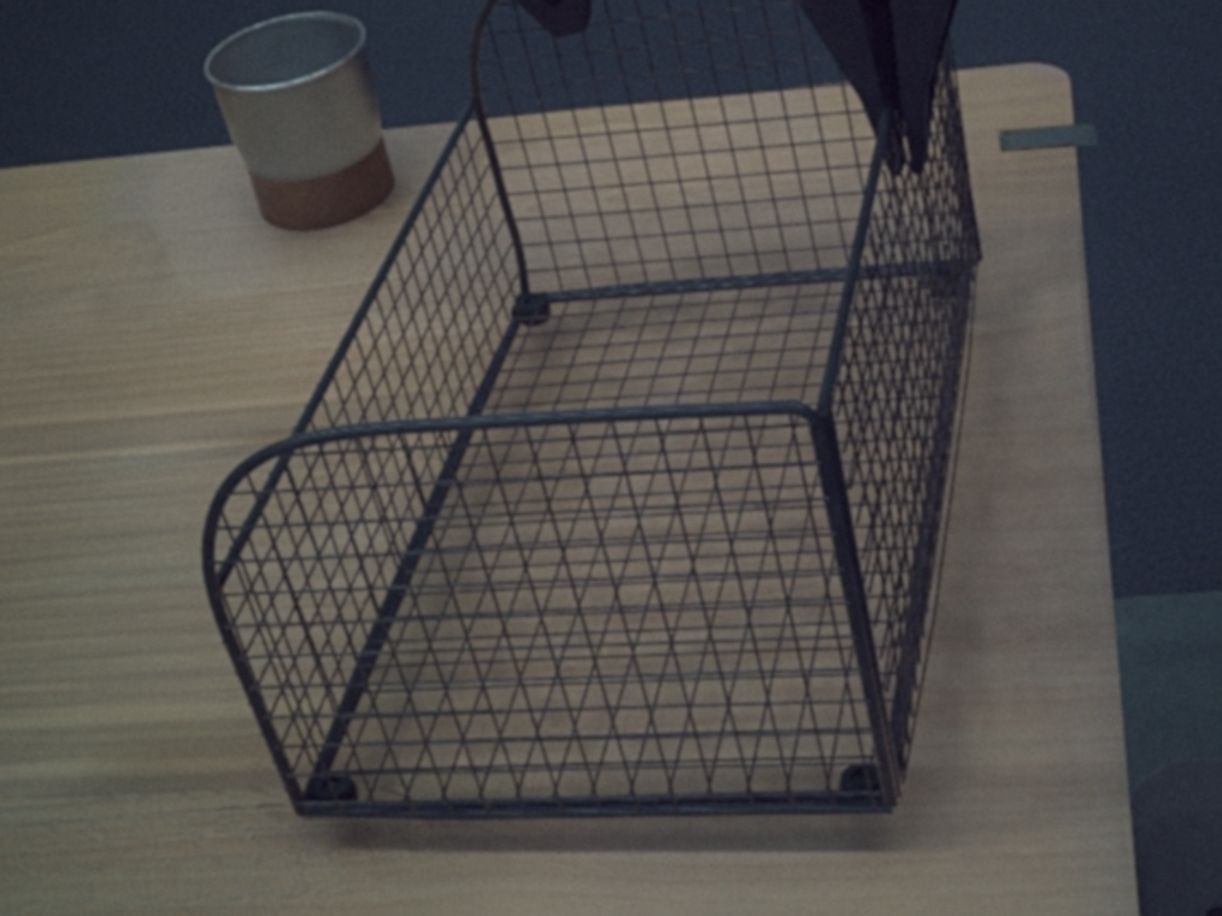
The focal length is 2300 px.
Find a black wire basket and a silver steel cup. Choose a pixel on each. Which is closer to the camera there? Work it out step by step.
Black wire basket: at (851, 795), depth: about 71.4 cm
Silver steel cup: at (329, 132), depth: about 109.3 cm
Compare the depths: 71.4 < 109.3
Answer: black wire basket
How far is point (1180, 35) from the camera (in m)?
2.407
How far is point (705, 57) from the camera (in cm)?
254.7
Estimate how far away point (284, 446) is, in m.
0.659
